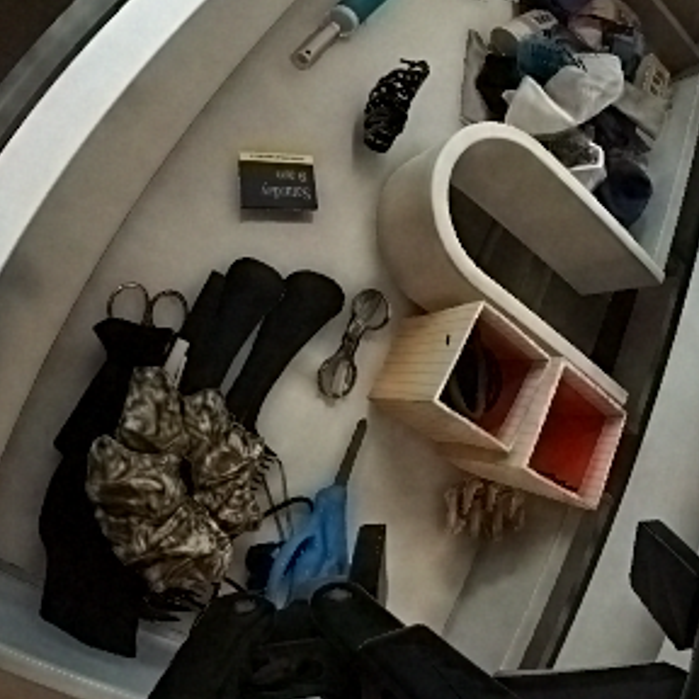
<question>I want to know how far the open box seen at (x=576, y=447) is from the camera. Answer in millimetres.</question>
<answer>369 mm</answer>
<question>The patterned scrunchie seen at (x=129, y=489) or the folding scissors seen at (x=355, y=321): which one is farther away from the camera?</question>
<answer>the folding scissors</answer>
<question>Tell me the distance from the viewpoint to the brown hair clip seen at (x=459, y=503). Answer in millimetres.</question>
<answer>386 mm</answer>
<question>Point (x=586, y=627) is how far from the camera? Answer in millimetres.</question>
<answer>288 mm</answer>
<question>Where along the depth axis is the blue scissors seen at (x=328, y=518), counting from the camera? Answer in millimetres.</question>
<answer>338 mm</answer>
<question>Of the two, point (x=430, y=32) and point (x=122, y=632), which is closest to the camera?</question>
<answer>point (x=122, y=632)</answer>
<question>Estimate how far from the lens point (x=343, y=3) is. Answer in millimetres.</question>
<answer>352 mm</answer>
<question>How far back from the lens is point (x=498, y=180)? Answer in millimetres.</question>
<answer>399 mm</answer>
